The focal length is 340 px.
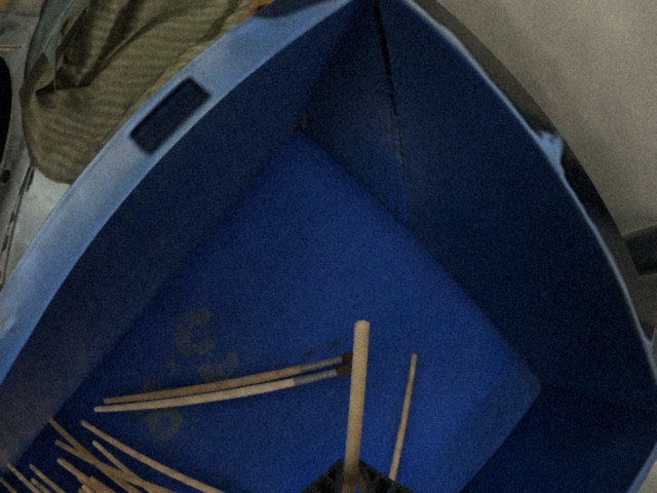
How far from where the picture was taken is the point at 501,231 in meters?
0.14

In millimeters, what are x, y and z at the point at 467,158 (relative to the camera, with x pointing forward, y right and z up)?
(123, 54, 34)

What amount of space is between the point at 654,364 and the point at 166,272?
0.26m

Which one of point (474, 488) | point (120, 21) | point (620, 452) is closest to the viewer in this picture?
point (620, 452)

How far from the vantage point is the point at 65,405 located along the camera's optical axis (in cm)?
16.5

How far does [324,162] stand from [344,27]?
0.342 ft

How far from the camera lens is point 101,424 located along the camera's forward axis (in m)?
0.17

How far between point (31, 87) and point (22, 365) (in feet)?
0.67

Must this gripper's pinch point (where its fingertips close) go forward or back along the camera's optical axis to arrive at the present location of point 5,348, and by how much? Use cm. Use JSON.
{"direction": "back", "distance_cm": 4.4}

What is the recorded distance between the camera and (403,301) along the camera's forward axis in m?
0.21

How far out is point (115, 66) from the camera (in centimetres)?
16.1

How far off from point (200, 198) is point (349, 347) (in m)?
0.12

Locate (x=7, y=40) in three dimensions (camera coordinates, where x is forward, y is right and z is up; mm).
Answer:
(171, -297, 191)

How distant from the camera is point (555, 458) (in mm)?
169

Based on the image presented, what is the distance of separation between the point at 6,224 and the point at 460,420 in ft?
1.19

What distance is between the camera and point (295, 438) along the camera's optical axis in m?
0.19

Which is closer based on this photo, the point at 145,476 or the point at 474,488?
the point at 145,476

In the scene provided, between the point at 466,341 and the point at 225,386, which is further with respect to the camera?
the point at 466,341

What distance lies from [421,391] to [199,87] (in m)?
0.21

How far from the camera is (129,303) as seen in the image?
0.14m

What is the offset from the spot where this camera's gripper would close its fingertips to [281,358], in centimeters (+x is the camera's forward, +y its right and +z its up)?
(8.6, -3.5, 1.2)

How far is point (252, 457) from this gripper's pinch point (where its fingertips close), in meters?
0.11

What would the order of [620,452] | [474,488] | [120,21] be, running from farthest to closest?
[474,488] > [120,21] > [620,452]

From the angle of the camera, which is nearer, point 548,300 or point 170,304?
point 548,300

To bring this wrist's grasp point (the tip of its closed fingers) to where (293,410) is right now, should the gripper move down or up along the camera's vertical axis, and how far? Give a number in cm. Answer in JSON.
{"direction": "down", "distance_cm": 2.2}

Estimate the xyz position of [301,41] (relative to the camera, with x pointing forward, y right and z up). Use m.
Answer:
(0.086, -0.008, 0.059)

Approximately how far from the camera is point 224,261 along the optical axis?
19.2 cm
